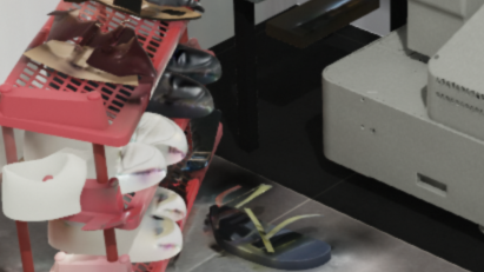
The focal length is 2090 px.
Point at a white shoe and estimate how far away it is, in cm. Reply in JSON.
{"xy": [19, 188], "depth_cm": 384.1}
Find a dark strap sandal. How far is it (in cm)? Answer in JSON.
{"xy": [227, 224], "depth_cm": 419.6}
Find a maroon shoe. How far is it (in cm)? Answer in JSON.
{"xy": [95, 58], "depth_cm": 395.0}
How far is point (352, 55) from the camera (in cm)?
434.6
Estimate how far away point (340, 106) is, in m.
4.256
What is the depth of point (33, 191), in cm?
384.2
